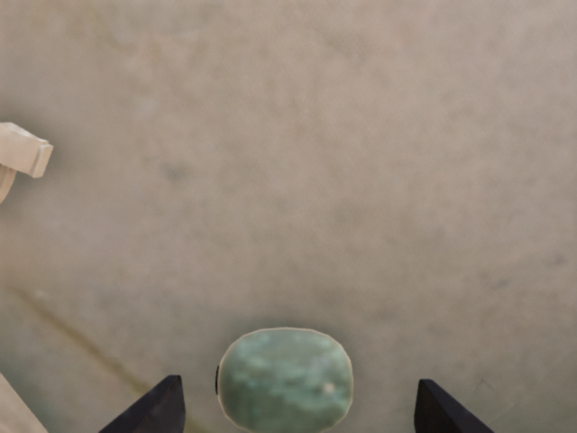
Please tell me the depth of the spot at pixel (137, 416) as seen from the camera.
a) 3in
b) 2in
a
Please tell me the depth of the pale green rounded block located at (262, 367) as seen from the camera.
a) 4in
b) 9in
a
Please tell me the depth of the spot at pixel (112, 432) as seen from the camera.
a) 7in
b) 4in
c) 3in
c
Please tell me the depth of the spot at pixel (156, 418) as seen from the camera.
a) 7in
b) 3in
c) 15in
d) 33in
b
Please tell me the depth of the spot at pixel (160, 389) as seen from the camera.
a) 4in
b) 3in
a
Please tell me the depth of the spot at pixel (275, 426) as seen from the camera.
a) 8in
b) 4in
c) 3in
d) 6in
b
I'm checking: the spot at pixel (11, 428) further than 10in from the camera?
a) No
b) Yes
a
